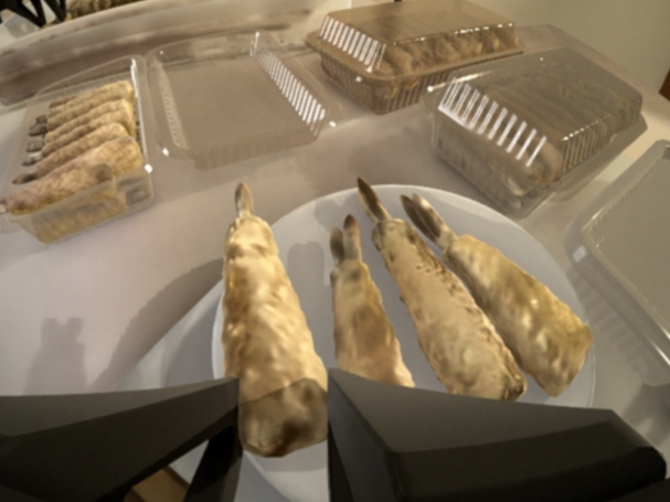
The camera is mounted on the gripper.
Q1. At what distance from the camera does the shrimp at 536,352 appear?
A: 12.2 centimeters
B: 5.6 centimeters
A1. A

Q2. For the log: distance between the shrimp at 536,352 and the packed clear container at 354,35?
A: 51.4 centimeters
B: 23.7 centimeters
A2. B

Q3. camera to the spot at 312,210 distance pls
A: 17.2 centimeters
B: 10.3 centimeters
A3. A

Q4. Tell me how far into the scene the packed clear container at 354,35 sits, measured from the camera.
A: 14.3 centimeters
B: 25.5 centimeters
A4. B

